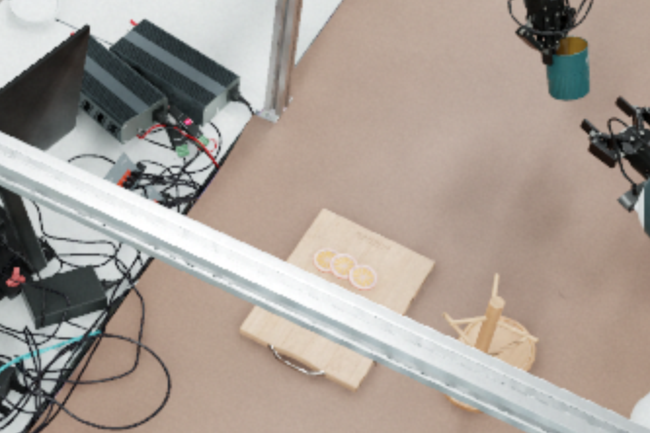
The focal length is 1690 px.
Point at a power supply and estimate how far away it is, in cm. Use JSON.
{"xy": [196, 84], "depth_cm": 338.9}
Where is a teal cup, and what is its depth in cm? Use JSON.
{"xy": [565, 80], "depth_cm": 315.9}
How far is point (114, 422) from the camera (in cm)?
295.1
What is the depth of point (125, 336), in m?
3.064
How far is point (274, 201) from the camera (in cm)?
326.7
